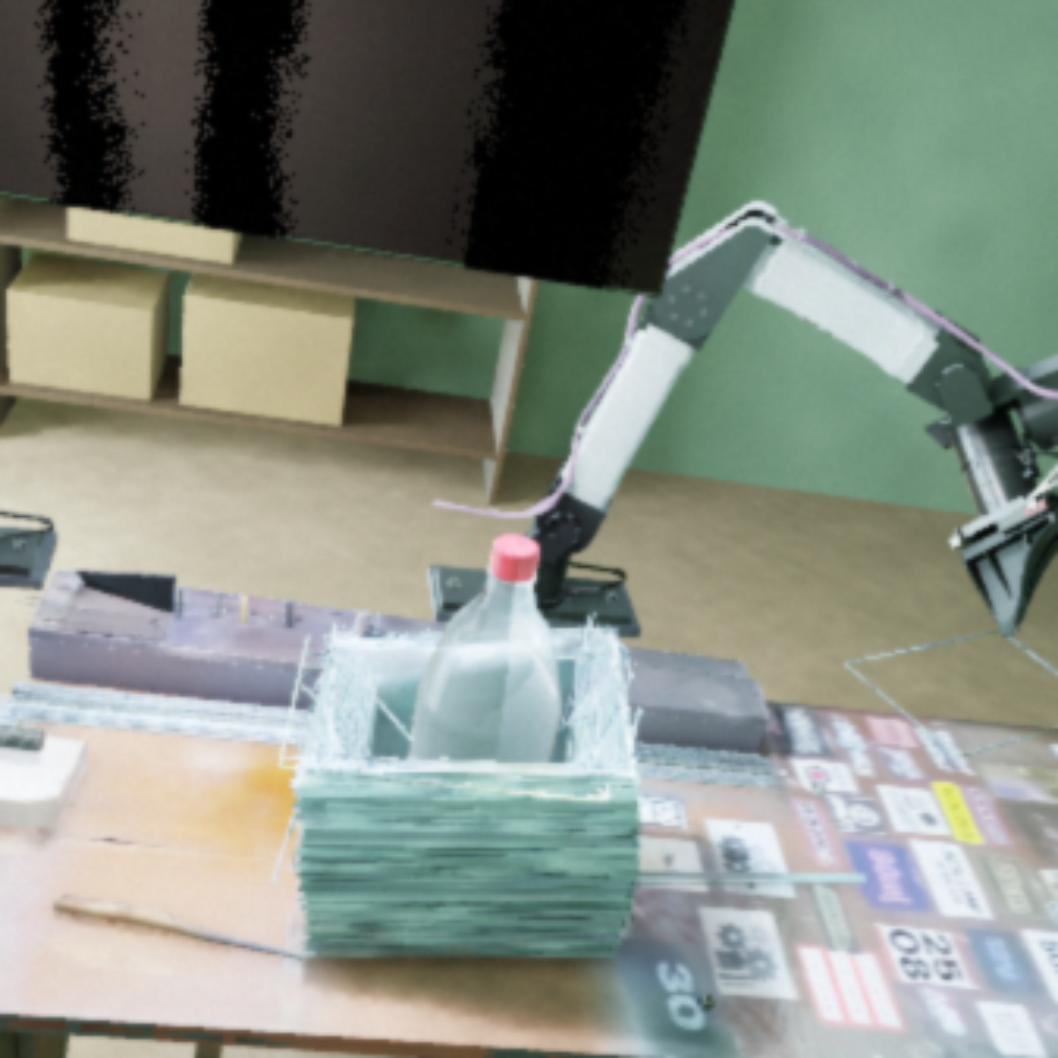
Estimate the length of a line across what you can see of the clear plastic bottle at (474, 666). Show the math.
Actual span: about 8.7 cm
Edge pixels: (430, 661), (558, 677)
Apparent span = sqrt((558 - 430)^2 + (677 - 661)^2) = 129 px
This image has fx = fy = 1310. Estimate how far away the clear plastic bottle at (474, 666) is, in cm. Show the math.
Distance = focal length * actual span / apparent span = 1310 * 8.7 / 129 = 88.3 cm
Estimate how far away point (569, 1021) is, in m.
0.95
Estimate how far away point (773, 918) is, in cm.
108.3
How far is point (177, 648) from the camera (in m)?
1.16
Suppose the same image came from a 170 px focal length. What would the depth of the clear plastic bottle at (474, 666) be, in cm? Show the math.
Distance = focal length * actual span / apparent span = 170 * 8.7 / 129 = 11.5 cm
